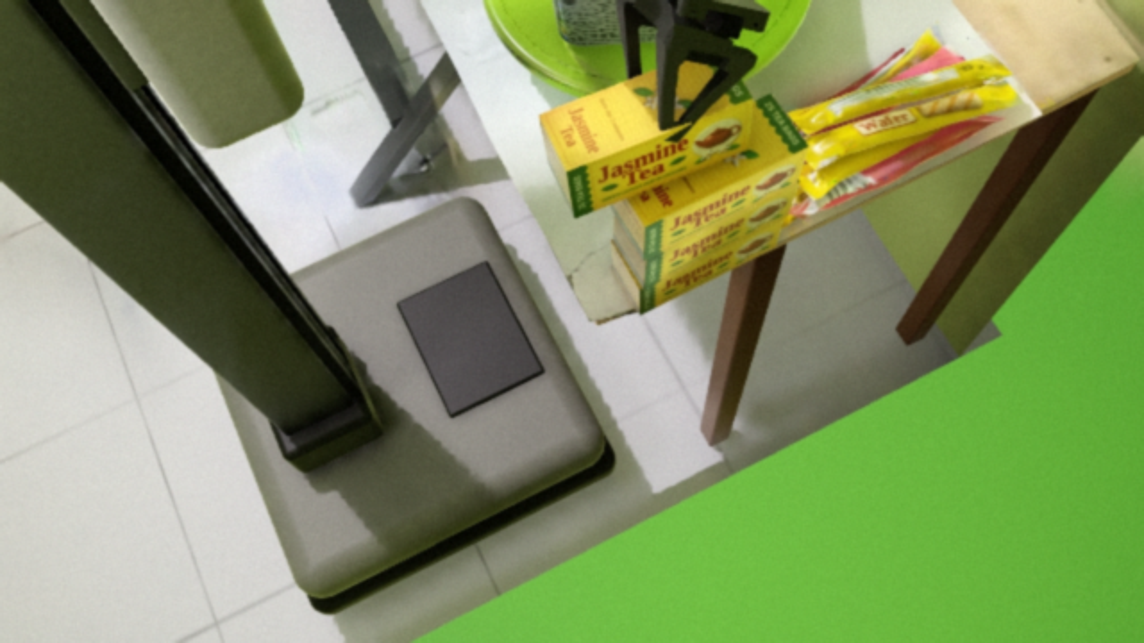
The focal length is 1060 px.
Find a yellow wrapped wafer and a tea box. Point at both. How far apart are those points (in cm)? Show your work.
Yellow wrapped wafer: pixel (880, 125), depth ~ 91.6 cm
Tea box: pixel (626, 136), depth ~ 71.9 cm
Gap in the image plane ~ 23.4 cm
Depth gap = 91.6 - 71.9 = 19.7 cm
Straight-line distance = sqrt(gap in the image plane**2 + depth gap**2) = sqrt(23.4**2 + 19.7**2) = 30.6 cm
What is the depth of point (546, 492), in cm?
154.1
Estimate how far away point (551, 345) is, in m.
1.543
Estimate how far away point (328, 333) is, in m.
1.382
